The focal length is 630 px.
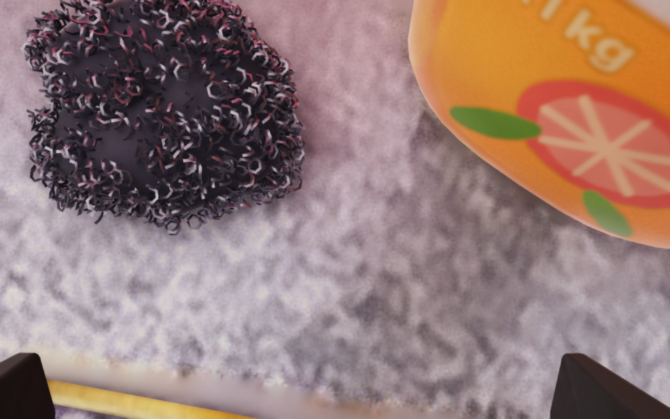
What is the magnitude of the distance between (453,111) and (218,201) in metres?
0.063

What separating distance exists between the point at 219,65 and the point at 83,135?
0.037 meters

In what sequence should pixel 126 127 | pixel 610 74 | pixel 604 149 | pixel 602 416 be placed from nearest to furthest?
pixel 602 416 → pixel 610 74 → pixel 604 149 → pixel 126 127

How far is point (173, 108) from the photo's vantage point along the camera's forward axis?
0.487 feet

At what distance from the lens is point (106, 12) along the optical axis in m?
0.154

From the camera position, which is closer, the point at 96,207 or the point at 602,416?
the point at 602,416

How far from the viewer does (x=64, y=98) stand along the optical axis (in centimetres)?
15.4

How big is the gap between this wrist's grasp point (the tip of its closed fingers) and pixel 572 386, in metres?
0.041

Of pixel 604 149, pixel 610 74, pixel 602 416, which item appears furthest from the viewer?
pixel 604 149

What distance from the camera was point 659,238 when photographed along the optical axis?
0.151 m

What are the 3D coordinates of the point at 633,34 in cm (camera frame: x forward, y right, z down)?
(9.6, 4.5, -2.6)

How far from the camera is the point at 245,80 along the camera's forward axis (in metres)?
0.148

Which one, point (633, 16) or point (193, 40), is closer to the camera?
point (633, 16)

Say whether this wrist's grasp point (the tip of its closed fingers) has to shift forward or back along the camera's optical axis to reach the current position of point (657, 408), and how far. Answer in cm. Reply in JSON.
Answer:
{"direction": "back", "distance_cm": 2.4}

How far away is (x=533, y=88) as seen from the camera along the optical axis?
4.92 inches

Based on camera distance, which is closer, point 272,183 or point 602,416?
point 602,416

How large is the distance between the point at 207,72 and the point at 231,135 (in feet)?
0.052

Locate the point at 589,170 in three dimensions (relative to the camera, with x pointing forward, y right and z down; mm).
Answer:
(137, 55, -8)

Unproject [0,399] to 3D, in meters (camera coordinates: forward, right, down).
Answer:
(0.085, -0.045, 0.026)

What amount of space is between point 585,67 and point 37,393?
0.104 metres

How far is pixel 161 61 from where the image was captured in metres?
0.149

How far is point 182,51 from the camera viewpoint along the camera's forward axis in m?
0.148

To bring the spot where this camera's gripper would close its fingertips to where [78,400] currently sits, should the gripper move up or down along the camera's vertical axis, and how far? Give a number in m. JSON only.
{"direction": "down", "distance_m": 0.021}

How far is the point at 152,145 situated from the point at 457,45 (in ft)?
0.236

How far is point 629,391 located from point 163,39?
12.2 centimetres

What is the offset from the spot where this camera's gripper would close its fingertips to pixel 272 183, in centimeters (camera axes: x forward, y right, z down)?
(6.5, -1.1, -3.4)

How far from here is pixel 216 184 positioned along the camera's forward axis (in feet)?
0.517
